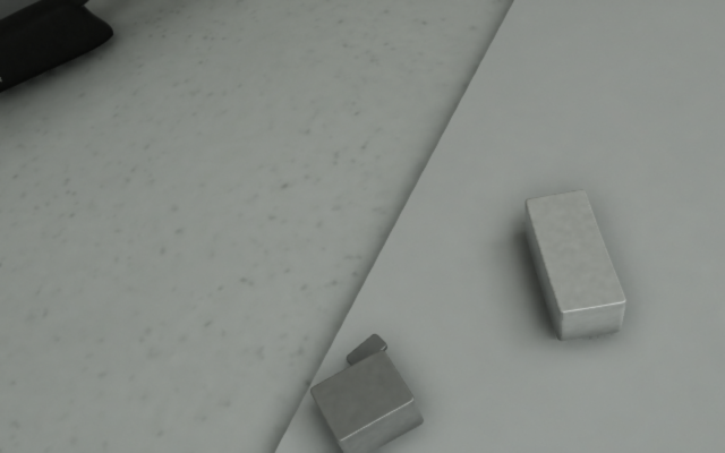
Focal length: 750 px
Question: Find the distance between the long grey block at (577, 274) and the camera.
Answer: Roughly 9.1 inches.

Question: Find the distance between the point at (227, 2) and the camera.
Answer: Roughly 15.5 inches.

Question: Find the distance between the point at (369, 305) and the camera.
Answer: Roughly 10.3 inches.

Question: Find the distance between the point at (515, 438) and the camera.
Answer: Roughly 8.9 inches.

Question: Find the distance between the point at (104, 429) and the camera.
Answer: Roughly 10.4 inches.

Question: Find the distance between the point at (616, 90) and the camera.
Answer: Roughly 11.7 inches.

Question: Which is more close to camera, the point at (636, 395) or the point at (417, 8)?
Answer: The point at (636, 395).

